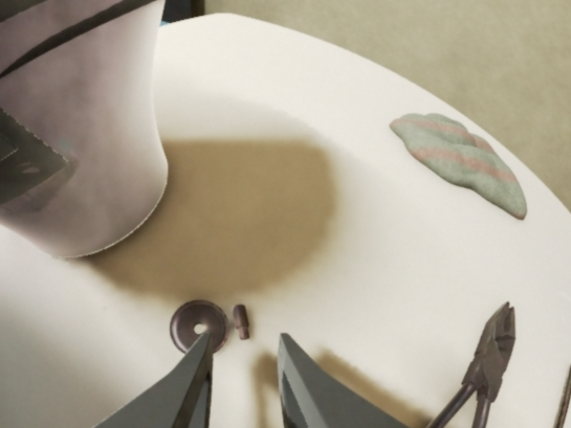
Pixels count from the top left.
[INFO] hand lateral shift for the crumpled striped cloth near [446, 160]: Right: 178 millimetres
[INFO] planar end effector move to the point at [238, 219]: Left: 3 millimetres / up: 21 millimetres
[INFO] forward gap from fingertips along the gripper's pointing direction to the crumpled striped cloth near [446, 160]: 130 millimetres
